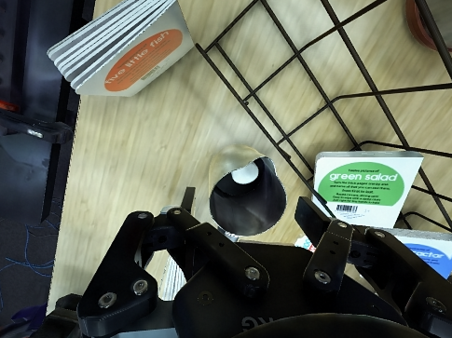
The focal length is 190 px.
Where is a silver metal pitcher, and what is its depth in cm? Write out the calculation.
Pixel: (236, 219)
Edge pixels: (224, 148), (261, 233)
Apparent size = √((261 − 224)² + (233 − 148)²) = 93 px
Actual size ≈ 10.1 cm
Depth = focal length × actual size ÷ apparent size = 190 × 10.1 ÷ 93 = 20.6 cm
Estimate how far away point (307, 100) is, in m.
0.224
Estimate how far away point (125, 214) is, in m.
0.272
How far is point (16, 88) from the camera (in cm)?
23.0
